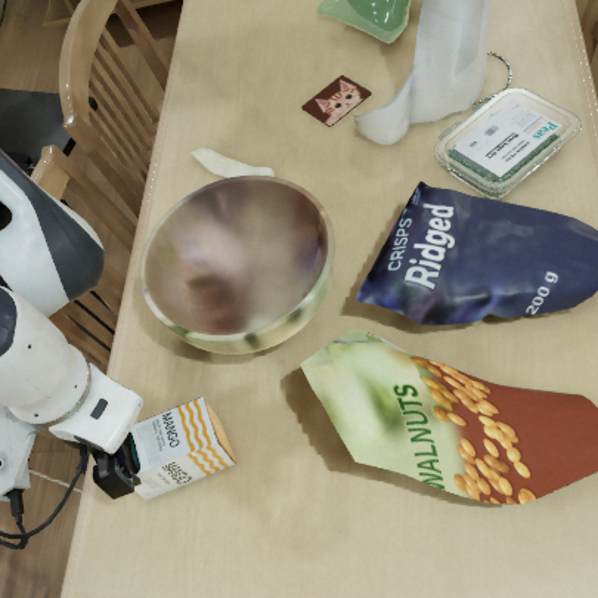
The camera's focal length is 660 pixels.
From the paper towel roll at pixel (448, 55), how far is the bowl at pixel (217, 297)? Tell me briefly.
Looks like 0.495 m.

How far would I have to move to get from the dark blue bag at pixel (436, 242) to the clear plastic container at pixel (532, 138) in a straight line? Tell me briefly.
0.258 m

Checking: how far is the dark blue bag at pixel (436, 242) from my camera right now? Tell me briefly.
About 0.900 m.

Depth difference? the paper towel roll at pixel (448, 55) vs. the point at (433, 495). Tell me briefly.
Close to 0.201 m.

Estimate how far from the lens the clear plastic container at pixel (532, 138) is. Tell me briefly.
It's roughly 1.021 m from the lens.

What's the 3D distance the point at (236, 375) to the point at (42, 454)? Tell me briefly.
Straight line: 1.088 m.

